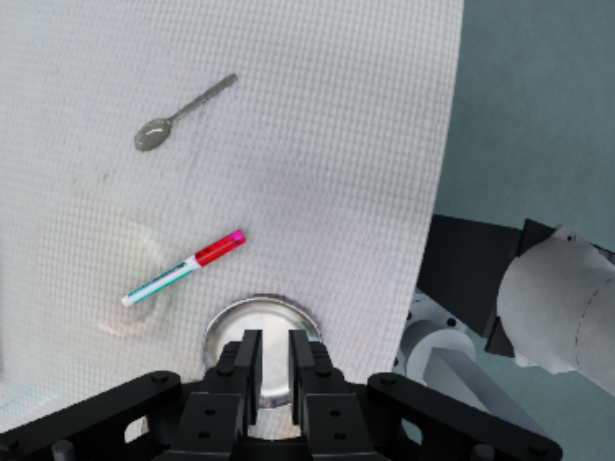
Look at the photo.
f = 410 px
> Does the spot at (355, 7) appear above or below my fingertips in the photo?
Above
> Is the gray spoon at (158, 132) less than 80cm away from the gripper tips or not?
Yes
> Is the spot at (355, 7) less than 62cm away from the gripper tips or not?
Yes
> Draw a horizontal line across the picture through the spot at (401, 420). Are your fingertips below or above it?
Above
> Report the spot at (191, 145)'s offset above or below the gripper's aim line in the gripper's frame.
Up 11.1cm
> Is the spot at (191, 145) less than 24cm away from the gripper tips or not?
No
